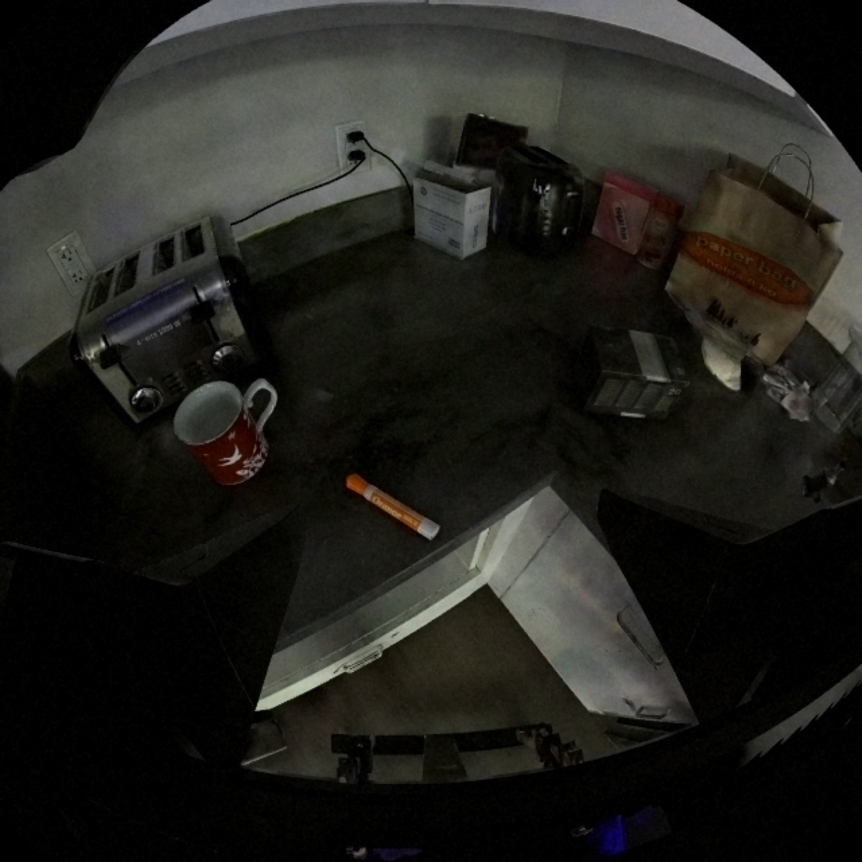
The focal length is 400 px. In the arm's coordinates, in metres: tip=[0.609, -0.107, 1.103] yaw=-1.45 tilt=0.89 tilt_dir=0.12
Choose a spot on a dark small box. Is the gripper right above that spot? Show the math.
Dark small box: at (610, 361)
Going straight down, the gripper lands at: (435, 658)
Gap right in the image ≈ 0.226 m
Gap up in the image ≈ 0.272 m
Image right, in the arm's axes = (cos(yaw), sin(yaw)) = (cos(-1.45), sin(-1.45)) = (0.121, -0.993)
Image up, in the arm's axes = (-sin(yaw), cos(yaw)) = (0.993, 0.121)
Move = gap right * image right + gap up * image up = 0.226 * (0.121, -0.993) + 0.272 * (0.993, 0.121) = (0.297, -0.192) m
New position = tip + move = (0.609, -0.107) + (0.297, -0.192) = (0.906, -0.299) m
Distance to move = sqrt(0.297^2 + (-0.192)^2) = 0.354 m
Lined up (within 0.02 m)? 0.354 >= 0.02, so no
